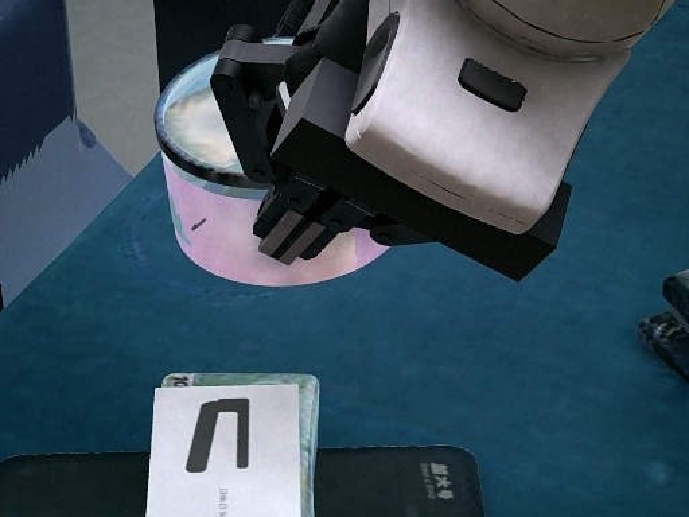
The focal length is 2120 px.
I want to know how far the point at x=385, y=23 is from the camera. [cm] 64.2 centimetres
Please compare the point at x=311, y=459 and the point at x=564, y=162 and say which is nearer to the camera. The point at x=564, y=162
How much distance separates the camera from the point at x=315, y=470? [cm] 98.9 centimetres
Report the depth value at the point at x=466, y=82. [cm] 63.1 centimetres
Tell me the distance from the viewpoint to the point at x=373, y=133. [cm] 62.4 centimetres
